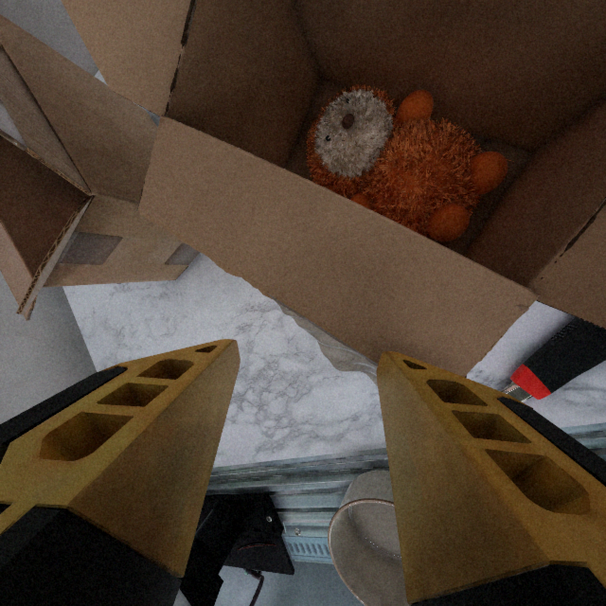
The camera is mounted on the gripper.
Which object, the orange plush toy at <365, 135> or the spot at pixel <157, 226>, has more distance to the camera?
the spot at pixel <157, 226>

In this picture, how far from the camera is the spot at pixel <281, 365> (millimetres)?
335 millimetres

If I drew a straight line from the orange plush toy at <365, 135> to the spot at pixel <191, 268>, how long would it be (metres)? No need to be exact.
0.31 metres

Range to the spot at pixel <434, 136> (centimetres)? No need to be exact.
18 centimetres

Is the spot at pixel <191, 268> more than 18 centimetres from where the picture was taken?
yes

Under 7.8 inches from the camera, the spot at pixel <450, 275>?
yes

